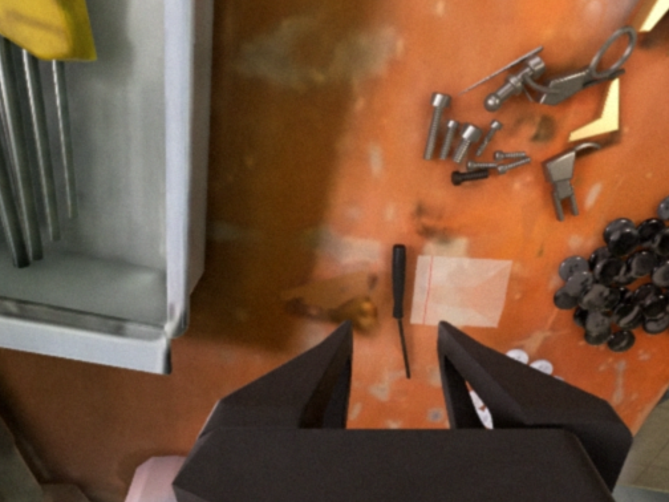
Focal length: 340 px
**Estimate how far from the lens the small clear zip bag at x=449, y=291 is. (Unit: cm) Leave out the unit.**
18.1

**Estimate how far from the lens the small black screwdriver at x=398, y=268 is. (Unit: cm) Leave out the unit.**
17.6

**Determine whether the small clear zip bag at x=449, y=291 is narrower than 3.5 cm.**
no

